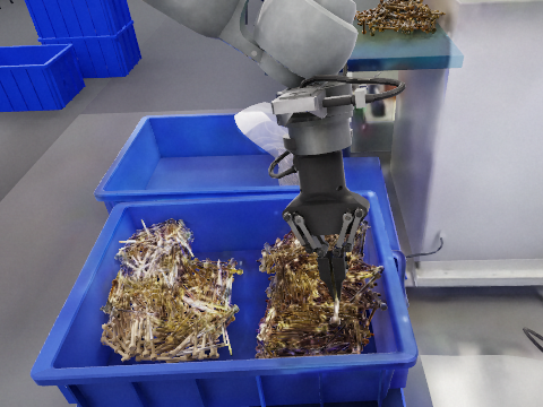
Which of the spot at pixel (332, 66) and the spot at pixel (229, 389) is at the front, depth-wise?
spot at pixel (332, 66)
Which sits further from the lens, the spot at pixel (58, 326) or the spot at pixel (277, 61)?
spot at pixel (58, 326)
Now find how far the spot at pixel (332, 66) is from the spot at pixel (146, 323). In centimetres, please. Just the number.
55.5
